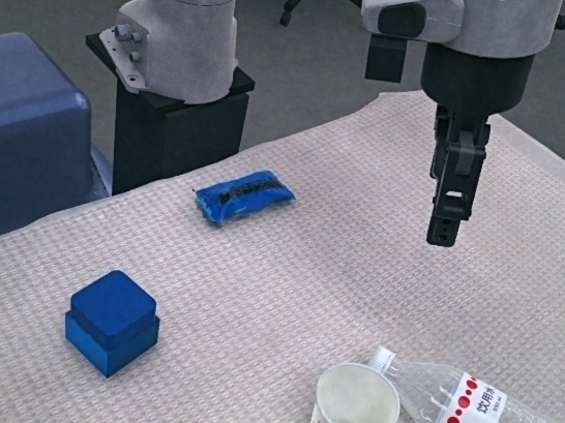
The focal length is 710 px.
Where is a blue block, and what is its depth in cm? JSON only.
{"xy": [105, 321], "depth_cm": 62.5}
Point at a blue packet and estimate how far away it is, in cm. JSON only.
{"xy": [257, 198], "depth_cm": 83.3}
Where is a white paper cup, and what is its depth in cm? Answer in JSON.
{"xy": [363, 411], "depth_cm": 63.0}
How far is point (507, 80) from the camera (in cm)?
48.9
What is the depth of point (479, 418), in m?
0.613
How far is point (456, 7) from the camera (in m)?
0.460
